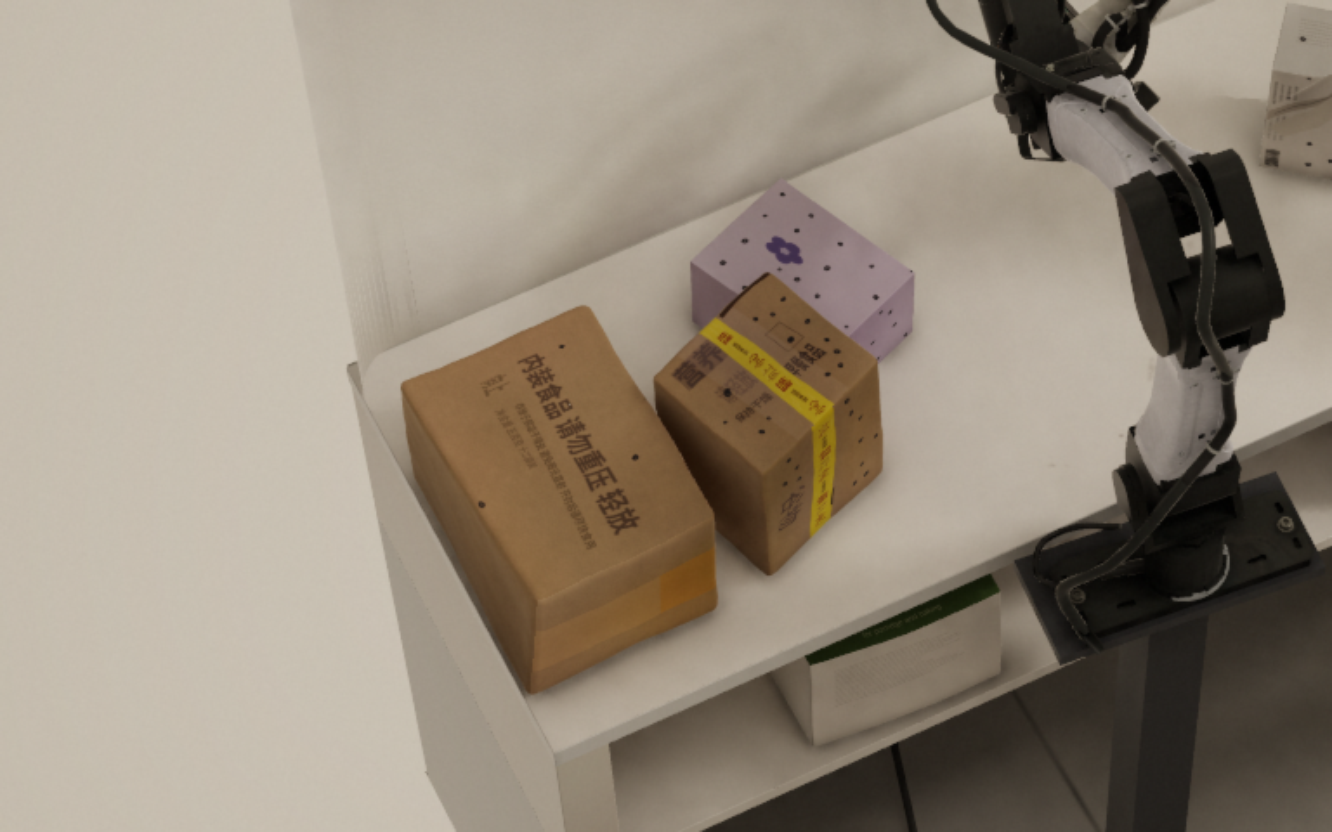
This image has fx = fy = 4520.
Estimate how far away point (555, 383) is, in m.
3.50
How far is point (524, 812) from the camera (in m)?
3.76
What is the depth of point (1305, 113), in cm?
368.0
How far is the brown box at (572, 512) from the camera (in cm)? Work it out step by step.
Actual span ≈ 25.9 cm
Endpoints: (487, 347), (639, 642)
Span in the image = √((639 − 487)² + (642 − 347)²) = 332 px
Distance from the camera = focal length × actual span ÷ span in the image = 4520 × 25.9 ÷ 332 = 352.6 cm
